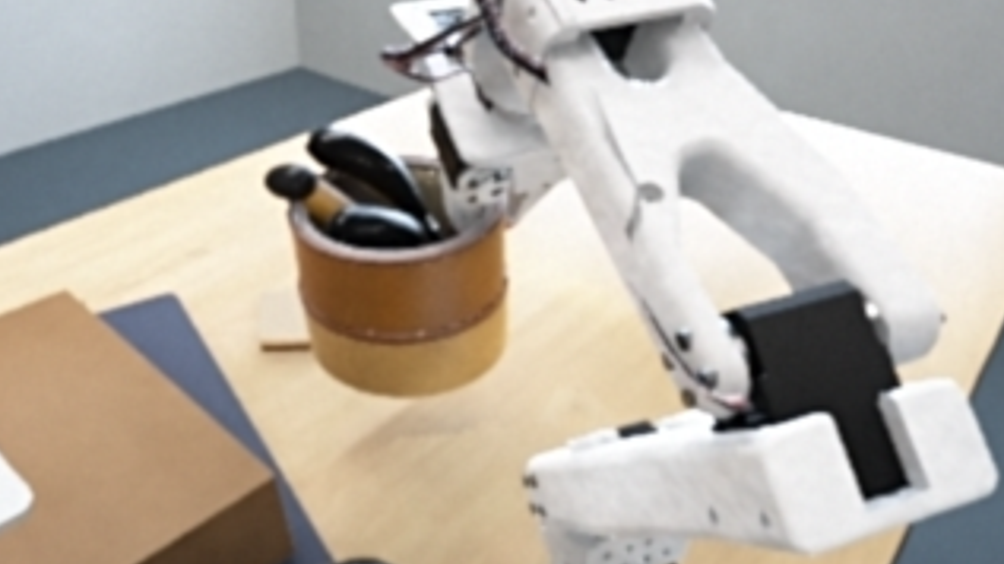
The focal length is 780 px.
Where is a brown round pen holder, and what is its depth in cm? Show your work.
Pixel: (384, 321)
Edge pixels: (298, 293), (506, 260)
Span in the image = √((506 - 298)² + (293 - 260)²) = 211 px
Actual span ≈ 9.9 cm
Depth = focal length × actual span / span in the image = 780 × 9.9 / 211 = 36.6 cm
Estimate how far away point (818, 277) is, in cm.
18.6
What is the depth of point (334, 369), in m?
0.38
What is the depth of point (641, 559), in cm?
28.7
